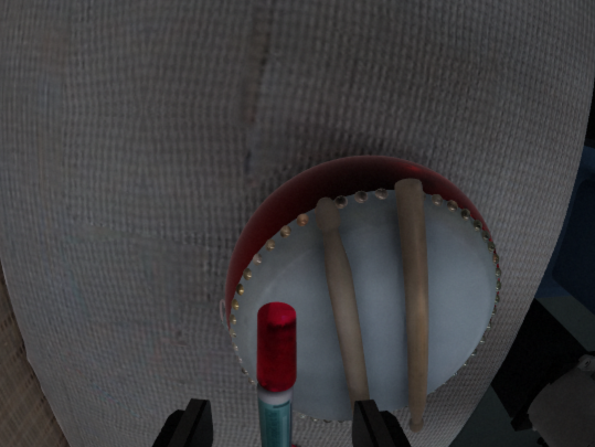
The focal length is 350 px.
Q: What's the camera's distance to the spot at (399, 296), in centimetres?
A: 22.5 centimetres
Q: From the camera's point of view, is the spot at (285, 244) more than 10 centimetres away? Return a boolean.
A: true
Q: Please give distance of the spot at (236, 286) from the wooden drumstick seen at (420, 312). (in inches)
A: 4.8 inches
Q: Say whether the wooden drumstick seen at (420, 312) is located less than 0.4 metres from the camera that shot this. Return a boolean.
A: true
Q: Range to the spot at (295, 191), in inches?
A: 9.4 inches
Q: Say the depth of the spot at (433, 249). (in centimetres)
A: 21.3 centimetres
